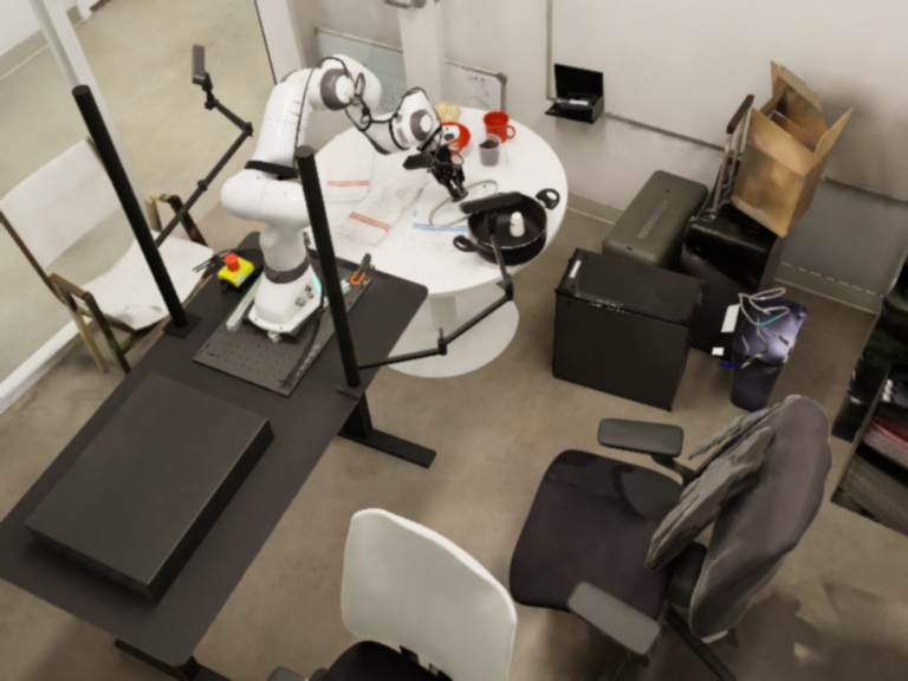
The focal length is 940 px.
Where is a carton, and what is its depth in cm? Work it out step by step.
Pixel: (774, 141)
Endpoints: (750, 217), (810, 87)
Apparent size = √((810 − 750)² + (217 − 87)²) = 143 px
Real size ≈ 43.6 cm
Distance from the camera = focal length × real size / apparent size = 940 × 43.6 / 143 = 286.6 cm
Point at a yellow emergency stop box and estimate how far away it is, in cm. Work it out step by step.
Pixel: (240, 278)
Endpoints: (221, 291), (250, 262)
Apparent size = √((250 − 221)² + (291 − 262)²) = 41 px
Real size ≈ 11.5 cm
Distance from the camera = focal length × real size / apparent size = 940 × 11.5 / 41 = 263.7 cm
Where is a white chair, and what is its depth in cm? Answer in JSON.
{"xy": [80, 192], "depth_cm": 338.5}
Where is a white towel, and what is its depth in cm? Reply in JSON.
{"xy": [388, 208], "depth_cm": 304.0}
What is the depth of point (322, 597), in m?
2.964
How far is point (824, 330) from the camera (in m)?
3.504
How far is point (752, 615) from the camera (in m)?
2.834
